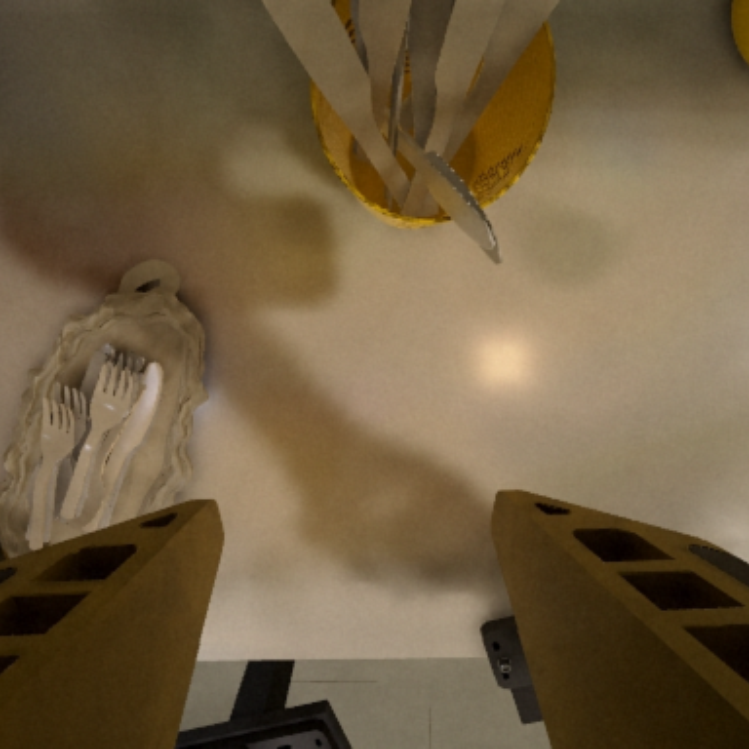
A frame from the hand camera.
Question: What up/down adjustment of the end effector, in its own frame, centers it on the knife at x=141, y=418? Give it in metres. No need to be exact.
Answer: down 0.09 m

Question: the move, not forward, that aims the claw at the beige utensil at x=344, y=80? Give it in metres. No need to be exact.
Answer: left 0.00 m; up 0.10 m

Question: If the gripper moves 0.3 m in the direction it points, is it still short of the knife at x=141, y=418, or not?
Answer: no

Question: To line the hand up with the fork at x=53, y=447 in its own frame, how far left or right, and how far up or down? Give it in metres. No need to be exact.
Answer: left 0.21 m; down 0.10 m

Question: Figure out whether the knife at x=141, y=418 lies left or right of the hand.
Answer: left

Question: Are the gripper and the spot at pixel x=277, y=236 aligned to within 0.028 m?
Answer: no

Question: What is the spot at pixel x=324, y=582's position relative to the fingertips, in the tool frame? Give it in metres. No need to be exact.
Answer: left 0.03 m; down 0.25 m; forward 0.16 m

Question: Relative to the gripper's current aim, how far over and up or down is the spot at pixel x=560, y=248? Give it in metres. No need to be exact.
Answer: right 0.14 m; up 0.03 m

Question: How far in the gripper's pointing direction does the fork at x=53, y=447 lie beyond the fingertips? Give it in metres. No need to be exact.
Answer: about 0.16 m

